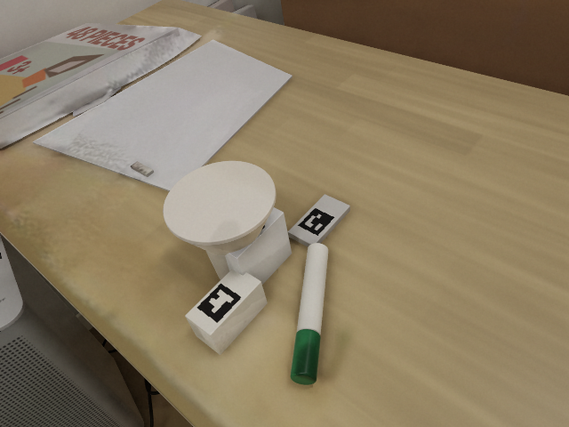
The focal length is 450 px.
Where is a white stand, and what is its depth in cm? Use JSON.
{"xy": [245, 253], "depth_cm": 37.1}
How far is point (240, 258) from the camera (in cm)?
36.7
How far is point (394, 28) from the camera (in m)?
0.79
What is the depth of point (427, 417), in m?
0.32
